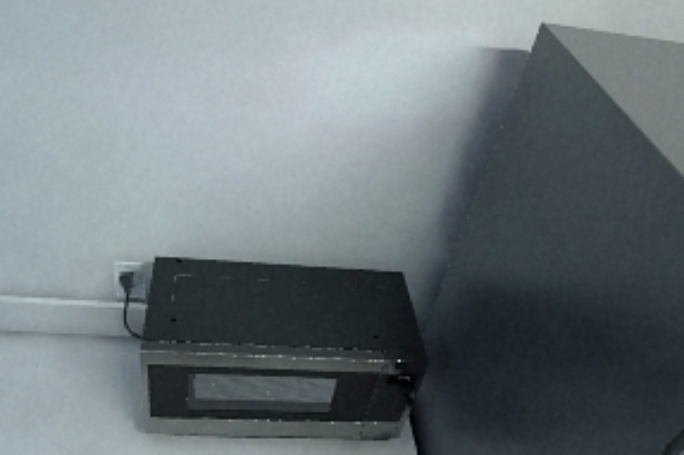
Q: What is the real-world size of the microwave near (x=363, y=379) at its longest?
(A) 259 cm (B) 124 cm (C) 60 cm (D) 29 cm
A: C
Q: How broad is the microwave near (x=363, y=379)?
(A) 76 cm (B) 41 cm
A: B
Q: From this vantage point, how far off is the microwave near (x=363, y=379)?
(A) 66 cm (B) 136 cm (C) 281 cm
A: B
